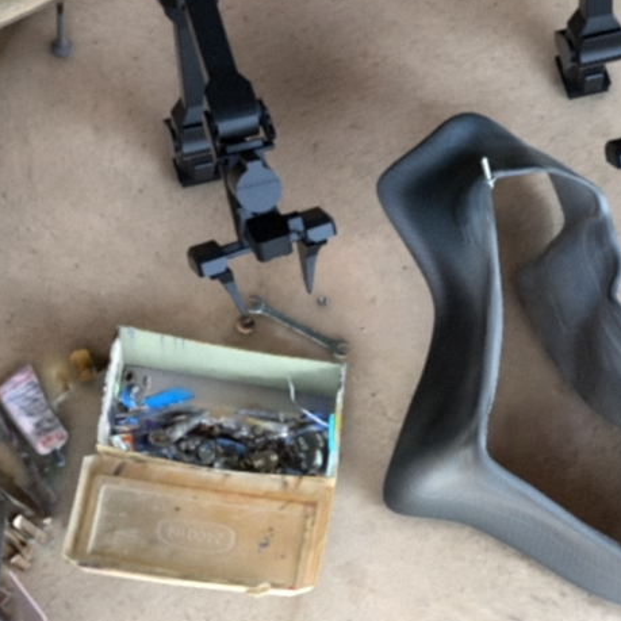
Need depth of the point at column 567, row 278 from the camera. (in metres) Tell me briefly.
Around 4.62 metres.

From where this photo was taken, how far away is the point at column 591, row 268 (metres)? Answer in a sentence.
The depth is 4.59 metres.

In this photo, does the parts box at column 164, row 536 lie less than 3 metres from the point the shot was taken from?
no

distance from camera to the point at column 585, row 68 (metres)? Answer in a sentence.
I'd estimate 4.75 metres.

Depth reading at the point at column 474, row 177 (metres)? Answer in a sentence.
I'd say 4.50 metres.

